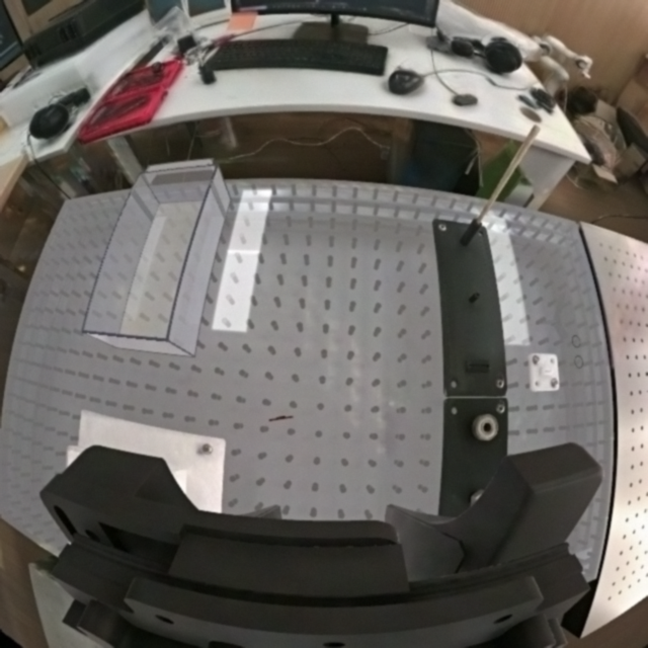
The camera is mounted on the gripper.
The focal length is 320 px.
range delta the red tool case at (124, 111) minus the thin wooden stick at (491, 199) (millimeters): 250
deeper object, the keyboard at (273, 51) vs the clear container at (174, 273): keyboard
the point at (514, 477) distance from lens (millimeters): 43
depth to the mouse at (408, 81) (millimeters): 488
